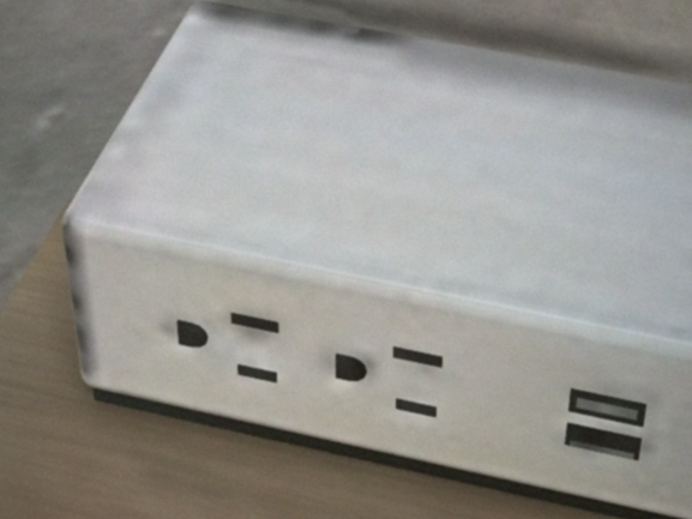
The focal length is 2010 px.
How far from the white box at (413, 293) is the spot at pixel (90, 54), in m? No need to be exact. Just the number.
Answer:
0.12
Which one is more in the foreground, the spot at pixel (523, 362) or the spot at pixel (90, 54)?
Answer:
spot at pixel (523, 362)
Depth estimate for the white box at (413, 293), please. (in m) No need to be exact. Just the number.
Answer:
0.34
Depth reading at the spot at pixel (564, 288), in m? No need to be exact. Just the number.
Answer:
0.34
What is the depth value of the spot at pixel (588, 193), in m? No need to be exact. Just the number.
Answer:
0.36
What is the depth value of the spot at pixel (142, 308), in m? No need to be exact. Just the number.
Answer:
0.36
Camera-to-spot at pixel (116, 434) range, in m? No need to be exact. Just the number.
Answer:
0.38
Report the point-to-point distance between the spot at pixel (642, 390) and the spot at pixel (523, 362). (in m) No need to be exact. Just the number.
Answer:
0.02
